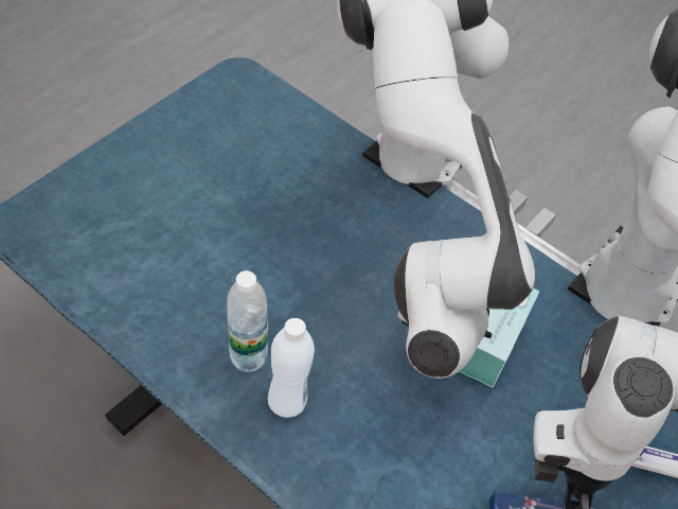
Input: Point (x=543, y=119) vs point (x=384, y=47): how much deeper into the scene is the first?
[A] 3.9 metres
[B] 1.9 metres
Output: [B] 1.9 metres
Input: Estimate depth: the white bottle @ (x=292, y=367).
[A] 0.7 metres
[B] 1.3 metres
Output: [B] 1.3 metres
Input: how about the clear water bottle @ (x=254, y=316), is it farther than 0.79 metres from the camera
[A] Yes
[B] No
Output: [A] Yes
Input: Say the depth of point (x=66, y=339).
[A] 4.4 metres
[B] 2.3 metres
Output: [B] 2.3 metres
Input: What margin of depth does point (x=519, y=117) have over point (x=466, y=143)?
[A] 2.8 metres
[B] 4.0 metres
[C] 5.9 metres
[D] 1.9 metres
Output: [D] 1.9 metres
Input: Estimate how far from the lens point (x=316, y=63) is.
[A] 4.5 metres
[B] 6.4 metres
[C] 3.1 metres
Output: [C] 3.1 metres
